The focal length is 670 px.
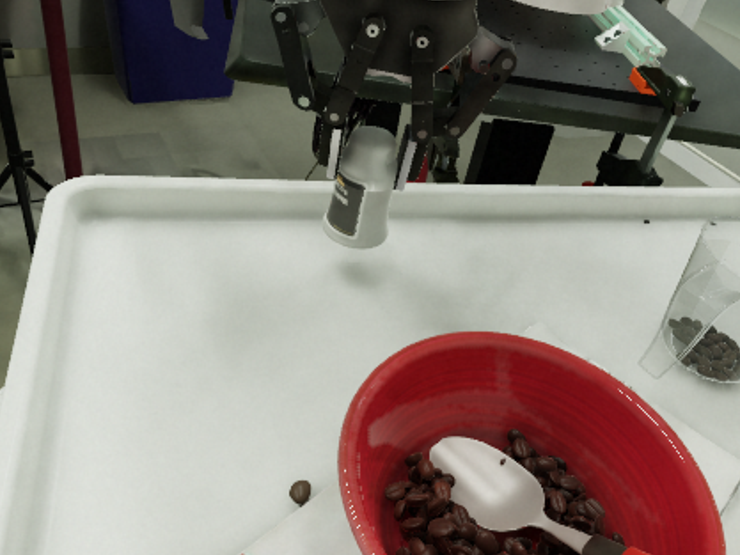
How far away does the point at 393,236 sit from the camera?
50.0 cm

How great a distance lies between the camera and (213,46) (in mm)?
2035

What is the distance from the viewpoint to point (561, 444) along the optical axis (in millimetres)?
346

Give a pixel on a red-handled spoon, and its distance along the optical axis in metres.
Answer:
(492, 484), 0.330 metres

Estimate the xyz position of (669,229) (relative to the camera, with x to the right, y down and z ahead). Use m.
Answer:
(0.262, -0.042, 0.576)

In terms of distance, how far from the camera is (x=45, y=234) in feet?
1.30

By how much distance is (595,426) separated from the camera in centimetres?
33.5

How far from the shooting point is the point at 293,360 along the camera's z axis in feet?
1.28

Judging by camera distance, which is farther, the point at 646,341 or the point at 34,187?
the point at 34,187

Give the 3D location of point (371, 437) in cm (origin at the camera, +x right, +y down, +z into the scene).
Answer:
(0.1, 7.1, 30.1)

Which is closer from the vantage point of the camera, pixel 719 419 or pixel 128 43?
pixel 719 419

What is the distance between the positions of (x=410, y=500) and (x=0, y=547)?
161 millimetres

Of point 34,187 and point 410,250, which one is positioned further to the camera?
point 34,187

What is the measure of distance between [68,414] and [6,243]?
133.9 cm

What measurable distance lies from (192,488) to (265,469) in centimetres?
3.5

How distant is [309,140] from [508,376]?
181.6cm

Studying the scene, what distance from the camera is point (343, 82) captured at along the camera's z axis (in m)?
0.36

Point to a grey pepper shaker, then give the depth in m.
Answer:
[370,188], 0.398 m

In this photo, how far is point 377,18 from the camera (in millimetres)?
334
